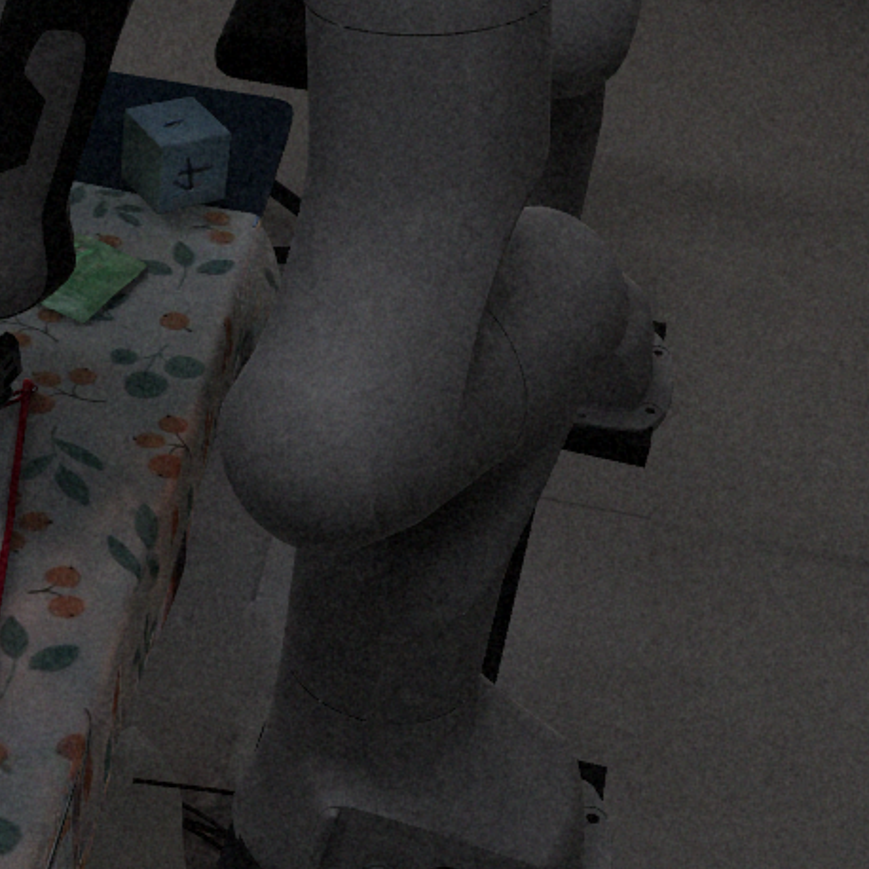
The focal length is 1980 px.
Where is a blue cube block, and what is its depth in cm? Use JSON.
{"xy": [194, 171], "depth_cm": 170.3}
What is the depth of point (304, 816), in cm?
108.4
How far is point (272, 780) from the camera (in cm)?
111.2
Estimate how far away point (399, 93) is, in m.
0.849
